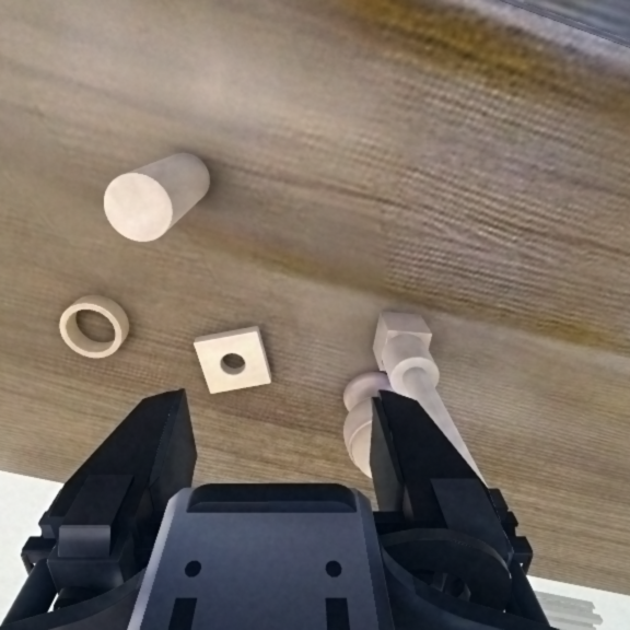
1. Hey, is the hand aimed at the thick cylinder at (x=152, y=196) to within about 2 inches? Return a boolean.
false
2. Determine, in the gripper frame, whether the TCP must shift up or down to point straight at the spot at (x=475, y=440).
down
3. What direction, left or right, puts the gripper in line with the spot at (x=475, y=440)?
right
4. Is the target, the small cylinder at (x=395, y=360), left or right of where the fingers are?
right
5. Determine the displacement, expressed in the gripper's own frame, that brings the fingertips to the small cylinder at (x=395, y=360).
2.4 inches to the right / 2.0 inches down / 4.7 inches forward
